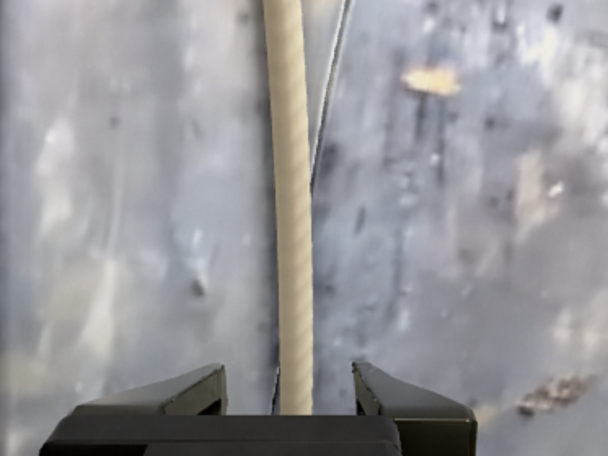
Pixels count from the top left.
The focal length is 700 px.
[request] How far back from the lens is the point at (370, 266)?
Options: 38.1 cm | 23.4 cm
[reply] 23.4 cm
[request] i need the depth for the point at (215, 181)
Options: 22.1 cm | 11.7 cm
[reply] 22.1 cm
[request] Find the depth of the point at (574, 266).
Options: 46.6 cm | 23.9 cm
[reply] 23.9 cm
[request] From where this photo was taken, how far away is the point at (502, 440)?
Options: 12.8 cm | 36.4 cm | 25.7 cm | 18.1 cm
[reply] 25.7 cm
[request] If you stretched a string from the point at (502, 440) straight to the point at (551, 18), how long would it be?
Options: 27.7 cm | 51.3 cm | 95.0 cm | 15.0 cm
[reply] 15.0 cm
